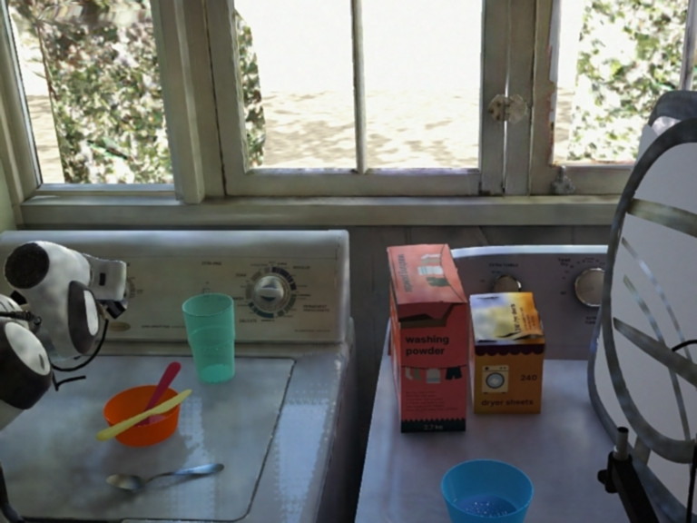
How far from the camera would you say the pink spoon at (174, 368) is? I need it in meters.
roughly 1.44 metres
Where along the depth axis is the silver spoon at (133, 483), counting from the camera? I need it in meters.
roughly 1.27 metres
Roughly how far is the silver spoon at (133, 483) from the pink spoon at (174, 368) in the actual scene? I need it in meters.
roughly 0.22 metres
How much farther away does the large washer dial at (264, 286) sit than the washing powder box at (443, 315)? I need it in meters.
roughly 0.32 metres
